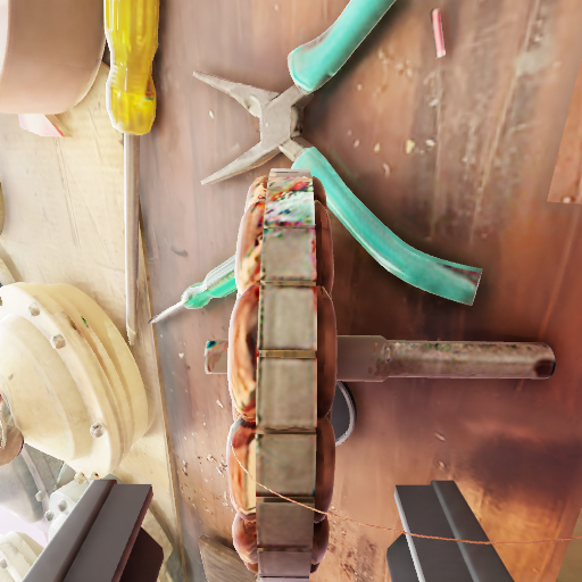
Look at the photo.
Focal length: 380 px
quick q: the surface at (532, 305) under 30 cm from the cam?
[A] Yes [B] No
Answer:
[A]
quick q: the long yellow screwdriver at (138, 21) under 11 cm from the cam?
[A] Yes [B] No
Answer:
[B]
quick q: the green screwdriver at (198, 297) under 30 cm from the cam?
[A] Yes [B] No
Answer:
[A]
